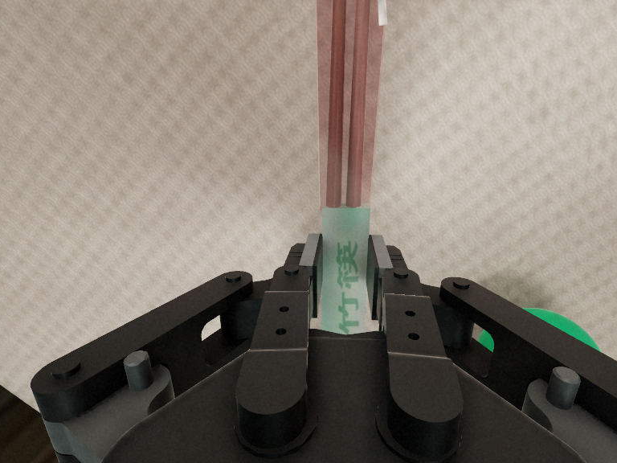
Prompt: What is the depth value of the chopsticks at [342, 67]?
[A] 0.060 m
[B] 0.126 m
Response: B

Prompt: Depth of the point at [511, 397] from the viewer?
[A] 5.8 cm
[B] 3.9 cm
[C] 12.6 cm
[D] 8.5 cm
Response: D

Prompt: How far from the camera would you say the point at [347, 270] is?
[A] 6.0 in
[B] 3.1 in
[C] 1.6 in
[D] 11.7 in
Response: A

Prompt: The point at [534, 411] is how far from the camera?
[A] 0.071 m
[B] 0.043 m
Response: A

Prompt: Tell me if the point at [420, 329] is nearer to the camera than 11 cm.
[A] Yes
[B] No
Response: A

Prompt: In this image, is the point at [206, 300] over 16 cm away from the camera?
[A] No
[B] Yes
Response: A

